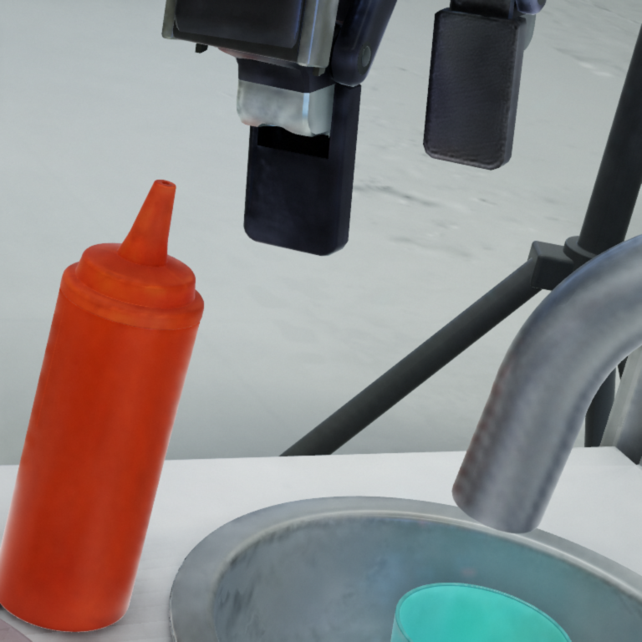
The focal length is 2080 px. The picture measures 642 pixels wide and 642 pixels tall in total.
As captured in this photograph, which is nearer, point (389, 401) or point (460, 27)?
point (460, 27)

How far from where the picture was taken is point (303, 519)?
592mm

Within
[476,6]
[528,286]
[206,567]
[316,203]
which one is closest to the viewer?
[316,203]

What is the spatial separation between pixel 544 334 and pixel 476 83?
12.0 centimetres

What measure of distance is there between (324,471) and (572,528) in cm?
7.7

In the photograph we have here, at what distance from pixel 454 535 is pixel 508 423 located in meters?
0.20

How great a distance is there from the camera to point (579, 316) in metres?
0.40

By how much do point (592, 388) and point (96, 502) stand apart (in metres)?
0.14

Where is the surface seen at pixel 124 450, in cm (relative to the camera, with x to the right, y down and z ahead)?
(-4.7, 3.1, 49.9)

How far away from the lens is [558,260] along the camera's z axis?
1.02 m

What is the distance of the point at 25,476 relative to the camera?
0.51 meters

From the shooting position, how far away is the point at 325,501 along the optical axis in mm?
605

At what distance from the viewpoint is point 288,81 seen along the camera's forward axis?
413 millimetres

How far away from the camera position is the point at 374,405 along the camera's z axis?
105.1 centimetres

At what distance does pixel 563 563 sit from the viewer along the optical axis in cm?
60.8

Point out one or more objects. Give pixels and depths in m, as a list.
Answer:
- red ketchup bottle (87,501): 0.502 m
- tap spout (537,422): 0.411 m

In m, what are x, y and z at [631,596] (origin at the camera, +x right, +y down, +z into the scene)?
(0.089, 0.079, 0.598)

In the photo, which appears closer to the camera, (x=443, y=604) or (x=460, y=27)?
(x=460, y=27)
